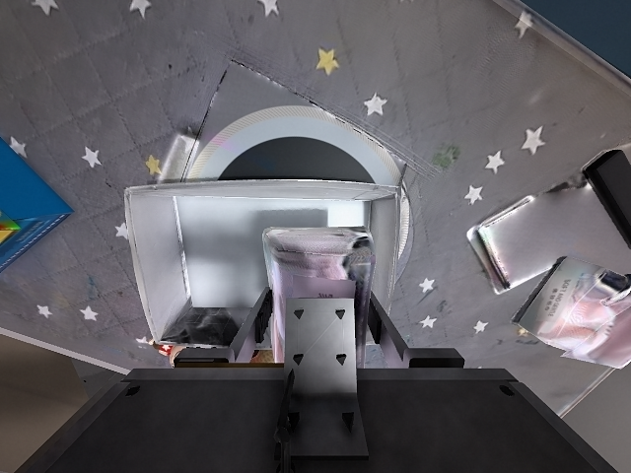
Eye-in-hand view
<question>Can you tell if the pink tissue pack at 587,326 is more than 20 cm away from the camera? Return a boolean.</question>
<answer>true</answer>
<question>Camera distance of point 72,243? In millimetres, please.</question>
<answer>285</answer>
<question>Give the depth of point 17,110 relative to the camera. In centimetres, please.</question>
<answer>24.1</answer>
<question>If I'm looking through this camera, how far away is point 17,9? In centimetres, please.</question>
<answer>21.6</answer>
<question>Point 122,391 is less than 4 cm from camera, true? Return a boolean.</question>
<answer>false</answer>
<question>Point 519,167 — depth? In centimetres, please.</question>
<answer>26.6</answer>
